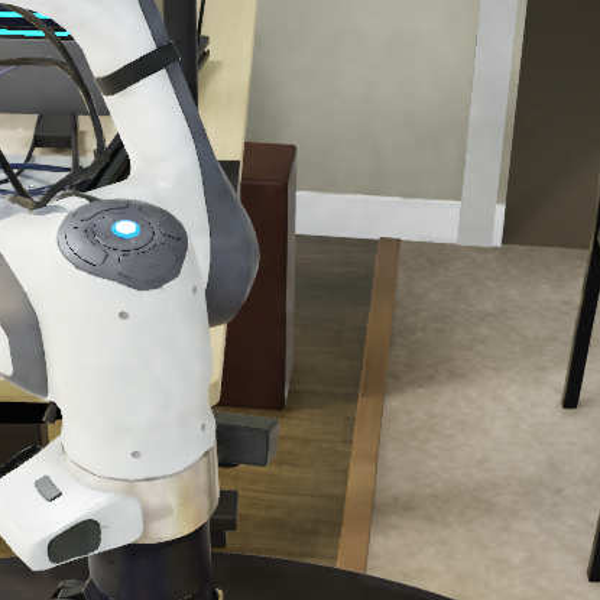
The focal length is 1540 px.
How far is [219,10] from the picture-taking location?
6.371 feet

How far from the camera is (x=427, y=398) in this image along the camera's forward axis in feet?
9.207

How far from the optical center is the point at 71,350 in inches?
31.60

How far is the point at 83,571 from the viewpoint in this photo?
124.7 cm

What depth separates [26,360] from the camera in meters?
0.841

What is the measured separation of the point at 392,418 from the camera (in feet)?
9.021

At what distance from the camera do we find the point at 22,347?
2.747 feet

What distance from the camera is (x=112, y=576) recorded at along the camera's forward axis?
0.883 meters

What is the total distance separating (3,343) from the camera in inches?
33.34

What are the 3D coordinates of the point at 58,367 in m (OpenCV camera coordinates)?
(-0.128, 0.036, 0.821)
